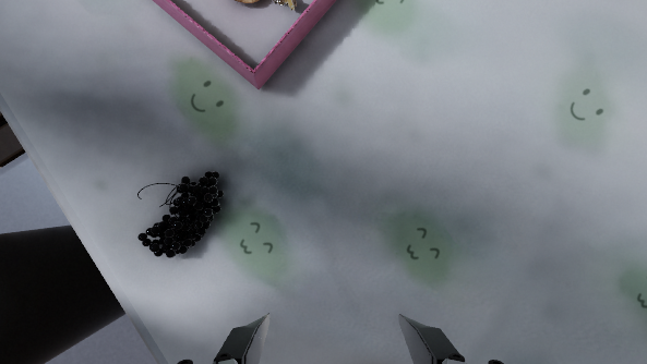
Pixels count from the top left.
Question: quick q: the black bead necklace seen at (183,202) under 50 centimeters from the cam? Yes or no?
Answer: Yes

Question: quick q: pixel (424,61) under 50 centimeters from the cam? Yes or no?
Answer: Yes

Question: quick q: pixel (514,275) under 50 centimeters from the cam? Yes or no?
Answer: Yes

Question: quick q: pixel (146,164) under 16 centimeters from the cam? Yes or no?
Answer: No

